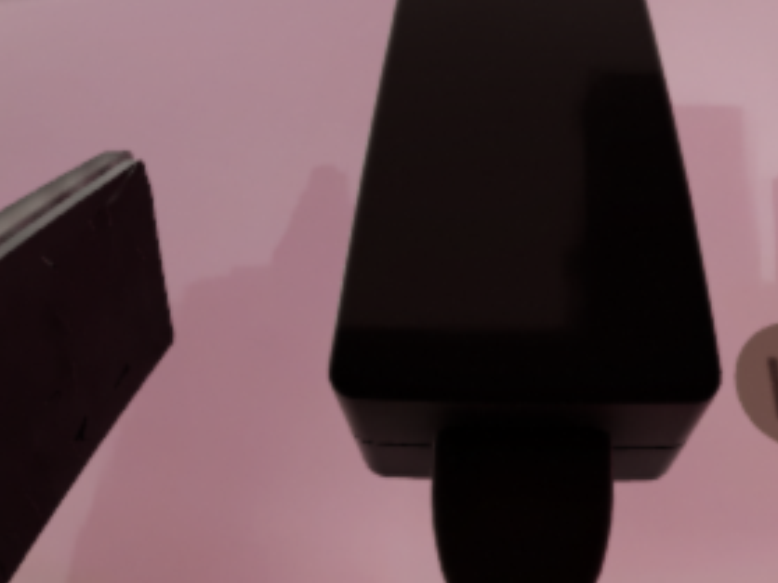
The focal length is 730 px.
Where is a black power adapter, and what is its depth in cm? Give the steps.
Position in the image: (586, 361)
Opposite edges: (331, 341), (715, 341)
Apparent span = 715 - 331 = 384 px
Real span ~ 4.3 cm
Distance from the camera = focal length * real span / apparent span = 730 * 4.3 / 384 = 8.2 cm
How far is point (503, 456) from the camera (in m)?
0.078
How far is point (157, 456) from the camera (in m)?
0.100
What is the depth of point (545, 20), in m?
0.113
